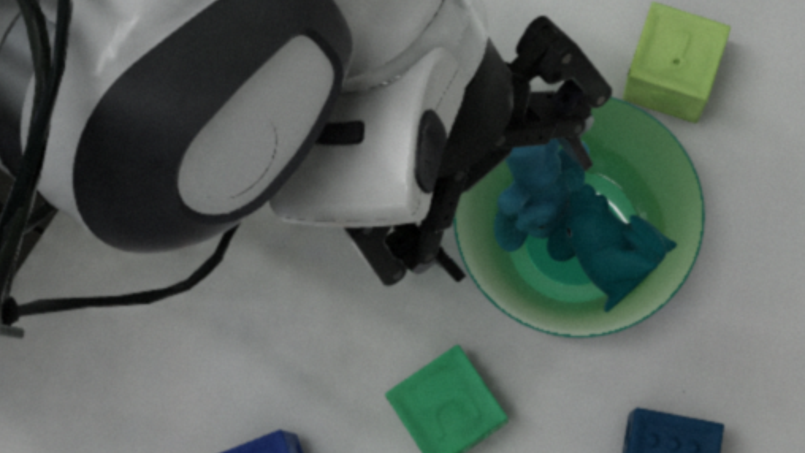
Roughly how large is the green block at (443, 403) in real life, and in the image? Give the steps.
Physical span ≈ 5.6 cm
Endpoints: (420, 369), (472, 446)
Span in the image = √((472 − 420)² + (446 − 369)²) = 93 px
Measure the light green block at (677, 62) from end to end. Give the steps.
Physical span ≈ 5.4 cm
Endpoints: (635, 49), (715, 75)
Span in the image = √((715 − 635)² + (75 − 49)²) = 84 px
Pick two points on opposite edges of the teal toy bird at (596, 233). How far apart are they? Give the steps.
Physical span ≈ 6.8 cm
Endpoints: (568, 205), (643, 280)
Span in the image = √((643 − 568)² + (280 − 205)²) = 106 px
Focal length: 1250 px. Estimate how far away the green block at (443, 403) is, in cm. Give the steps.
Distance = focal length × physical span / span in the image = 1250 × 5.6 / 93 = 75.3 cm
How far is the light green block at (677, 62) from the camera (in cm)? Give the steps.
Distance = focal length × physical span / span in the image = 1250 × 5.4 / 84 = 80.4 cm
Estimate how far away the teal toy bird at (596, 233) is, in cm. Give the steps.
Distance = focal length × physical span / span in the image = 1250 × 6.8 / 106 = 80.2 cm
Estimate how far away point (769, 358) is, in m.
0.81
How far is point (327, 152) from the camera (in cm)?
48.7
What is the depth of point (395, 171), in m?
0.48
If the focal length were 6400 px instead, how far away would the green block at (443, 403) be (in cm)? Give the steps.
Distance = focal length × physical span / span in the image = 6400 × 5.6 / 93 = 385.4 cm
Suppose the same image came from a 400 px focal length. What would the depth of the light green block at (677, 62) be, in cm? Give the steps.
Distance = focal length × physical span / span in the image = 400 × 5.4 / 84 = 25.7 cm
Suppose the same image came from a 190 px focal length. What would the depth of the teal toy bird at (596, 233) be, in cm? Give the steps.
Distance = focal length × physical span / span in the image = 190 × 6.8 / 106 = 12.2 cm
